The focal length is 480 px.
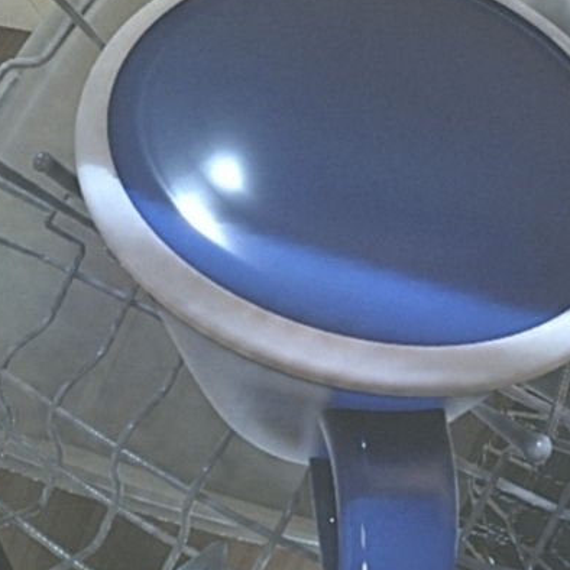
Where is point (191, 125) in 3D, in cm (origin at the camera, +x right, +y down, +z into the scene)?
(-1.2, -2.1, 6.0)

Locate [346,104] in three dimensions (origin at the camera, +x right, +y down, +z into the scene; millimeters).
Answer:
(8, -24, 62)

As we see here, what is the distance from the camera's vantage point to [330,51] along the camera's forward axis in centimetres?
6.7

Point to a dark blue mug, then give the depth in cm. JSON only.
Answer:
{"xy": [449, 220], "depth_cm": 5.4}

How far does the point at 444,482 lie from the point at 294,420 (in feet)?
0.089

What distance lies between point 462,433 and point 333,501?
0.413m

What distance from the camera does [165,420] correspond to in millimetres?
316

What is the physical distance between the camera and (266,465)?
357 mm

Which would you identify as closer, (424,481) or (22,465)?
(424,481)

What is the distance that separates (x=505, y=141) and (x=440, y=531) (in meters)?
0.051

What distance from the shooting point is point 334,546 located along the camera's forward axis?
9.4 centimetres

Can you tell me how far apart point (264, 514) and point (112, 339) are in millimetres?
228

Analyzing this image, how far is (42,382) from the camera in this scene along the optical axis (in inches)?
10.41

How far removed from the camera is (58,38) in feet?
0.478

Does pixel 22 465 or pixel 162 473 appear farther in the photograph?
pixel 22 465

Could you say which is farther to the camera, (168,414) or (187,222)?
(168,414)

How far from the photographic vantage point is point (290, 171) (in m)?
0.056

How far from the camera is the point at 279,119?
2.37 inches
